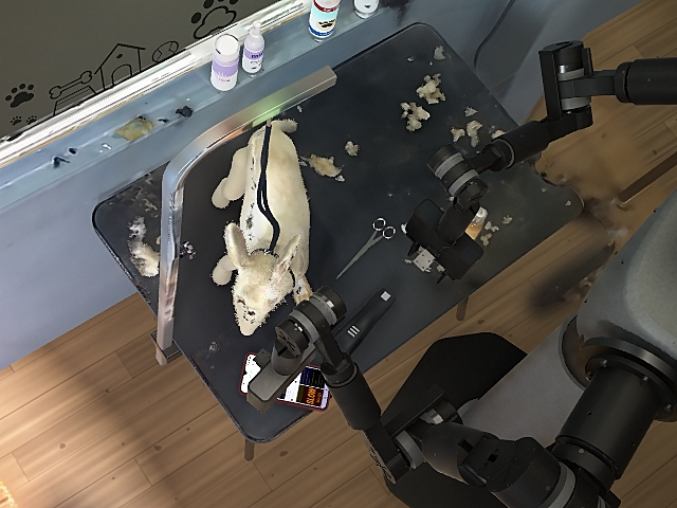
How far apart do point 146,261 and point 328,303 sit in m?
0.545

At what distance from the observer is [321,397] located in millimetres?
1919

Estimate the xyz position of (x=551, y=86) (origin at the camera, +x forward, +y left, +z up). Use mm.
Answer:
(1891, -391, 307)

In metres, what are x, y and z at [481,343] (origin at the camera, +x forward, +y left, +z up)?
(2.697, -0.375, -0.234)

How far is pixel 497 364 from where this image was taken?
105.55 inches

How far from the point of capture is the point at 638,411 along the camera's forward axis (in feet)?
4.697

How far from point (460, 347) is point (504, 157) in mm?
987

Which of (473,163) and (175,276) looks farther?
(473,163)

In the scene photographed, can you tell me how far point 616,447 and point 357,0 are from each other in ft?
3.543

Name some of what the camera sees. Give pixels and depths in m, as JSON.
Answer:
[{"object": "white powder bottle", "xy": [224, 76], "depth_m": 1.942}, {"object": "black hair clipper", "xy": [359, 326], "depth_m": 1.954}, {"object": "silver grooming scissors", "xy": [369, 242], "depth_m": 2.057}]

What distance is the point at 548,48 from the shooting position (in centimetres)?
189.2

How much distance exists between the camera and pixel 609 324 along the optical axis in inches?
59.01

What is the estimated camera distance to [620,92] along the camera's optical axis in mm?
1827

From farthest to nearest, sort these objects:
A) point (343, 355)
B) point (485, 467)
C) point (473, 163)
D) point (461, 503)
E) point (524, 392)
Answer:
point (461, 503) > point (524, 392) > point (473, 163) > point (343, 355) > point (485, 467)

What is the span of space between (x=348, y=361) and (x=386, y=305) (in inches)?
14.90

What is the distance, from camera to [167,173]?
1.329m

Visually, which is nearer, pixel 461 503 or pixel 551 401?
pixel 551 401

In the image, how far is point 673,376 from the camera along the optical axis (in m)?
1.420
